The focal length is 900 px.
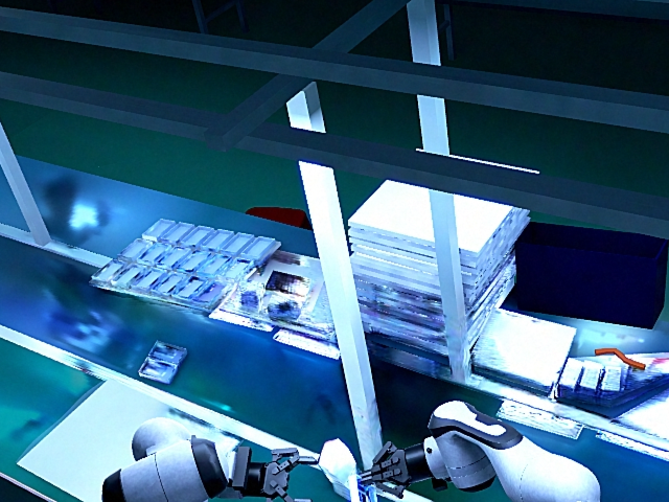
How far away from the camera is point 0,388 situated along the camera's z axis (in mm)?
2870

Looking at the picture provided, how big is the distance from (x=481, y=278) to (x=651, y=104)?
4.000ft

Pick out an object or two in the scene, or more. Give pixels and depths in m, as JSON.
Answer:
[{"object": "dark blue bin", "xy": [575, 260], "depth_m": 2.567}, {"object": "metal upright post", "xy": [324, 185], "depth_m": 1.740}]

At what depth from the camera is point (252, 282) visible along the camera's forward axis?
301.0cm

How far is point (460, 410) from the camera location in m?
1.77

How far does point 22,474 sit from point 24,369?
452mm

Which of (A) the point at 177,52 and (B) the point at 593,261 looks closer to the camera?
(A) the point at 177,52

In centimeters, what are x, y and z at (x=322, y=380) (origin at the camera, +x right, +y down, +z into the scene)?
(-3.6, 38.3, 268.7)

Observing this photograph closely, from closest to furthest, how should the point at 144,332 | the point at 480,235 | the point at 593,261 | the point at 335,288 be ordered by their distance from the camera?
the point at 335,288 < the point at 480,235 < the point at 593,261 < the point at 144,332

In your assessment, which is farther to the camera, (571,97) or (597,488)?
(597,488)

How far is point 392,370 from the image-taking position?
2.67 meters

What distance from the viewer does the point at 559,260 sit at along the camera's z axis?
2.59 metres

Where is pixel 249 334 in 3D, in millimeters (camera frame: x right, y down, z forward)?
(-273, 266, 2907)

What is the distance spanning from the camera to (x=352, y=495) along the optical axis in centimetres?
192.6

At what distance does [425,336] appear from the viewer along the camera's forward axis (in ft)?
8.63

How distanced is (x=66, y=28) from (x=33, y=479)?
4.289 ft

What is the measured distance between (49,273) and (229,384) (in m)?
1.01

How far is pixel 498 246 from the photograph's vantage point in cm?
248.2
